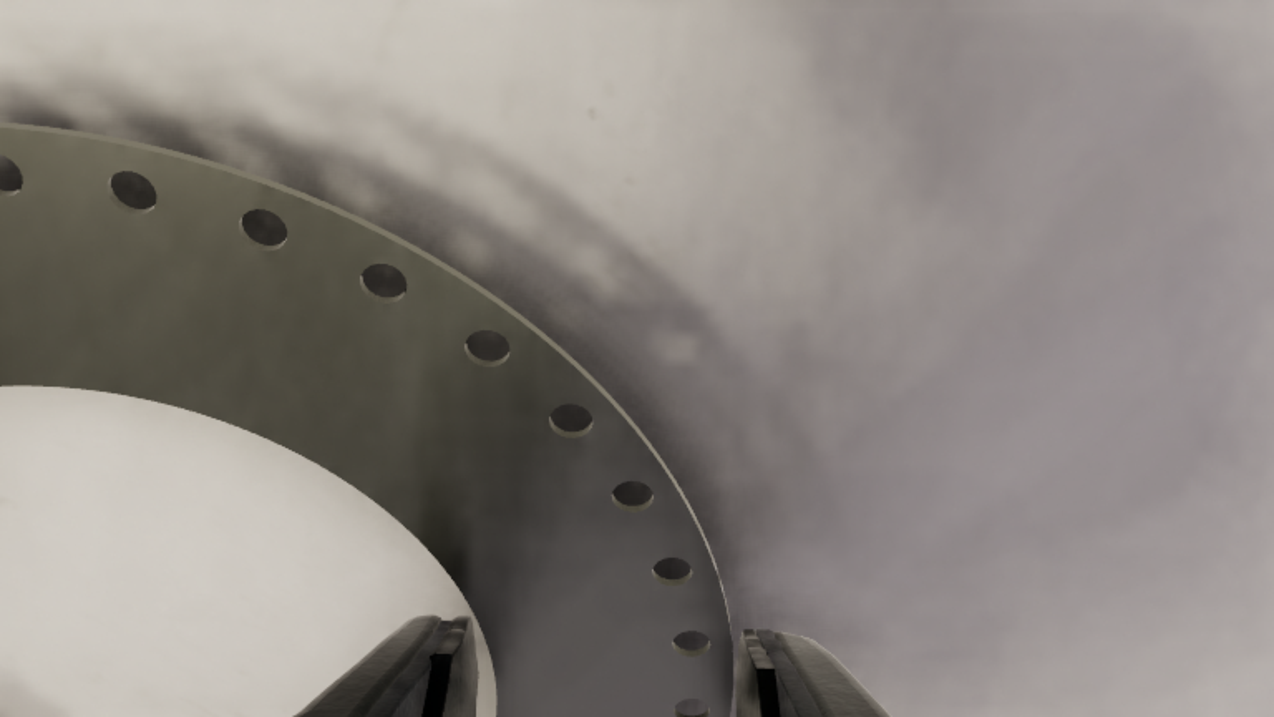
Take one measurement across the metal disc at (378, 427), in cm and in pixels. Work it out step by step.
Actual span ≈ 8.7 cm
Edge pixels: (20, 189), (733, 663)
Span in pixels = √((733 − 20)² + (663 − 189)²) = 856 px
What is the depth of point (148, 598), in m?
0.164
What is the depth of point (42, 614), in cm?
16.7
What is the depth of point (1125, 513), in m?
0.147
